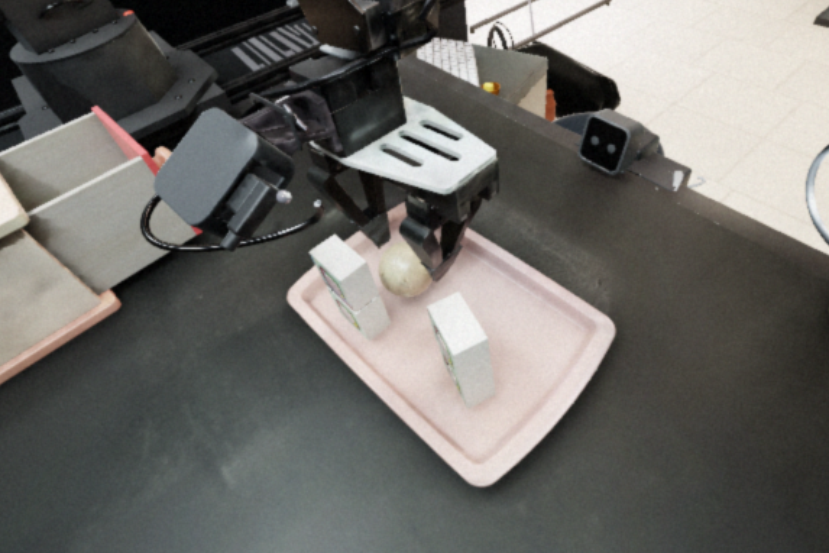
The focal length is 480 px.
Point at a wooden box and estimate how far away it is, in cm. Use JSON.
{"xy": [7, 259], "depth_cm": 32.3}
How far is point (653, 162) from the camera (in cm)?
46.6
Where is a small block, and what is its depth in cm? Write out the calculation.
Pixel: (350, 280)
Edge pixels: (322, 243), (368, 301)
Apparent size = √((368 − 322)² + (301 − 243)²) = 74 px
Actual size ≈ 4.9 cm
Depth = focal length × actual size ÷ apparent size = 480 × 4.9 ÷ 74 = 31.8 cm
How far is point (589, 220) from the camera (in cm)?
41.6
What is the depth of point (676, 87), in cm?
192.7
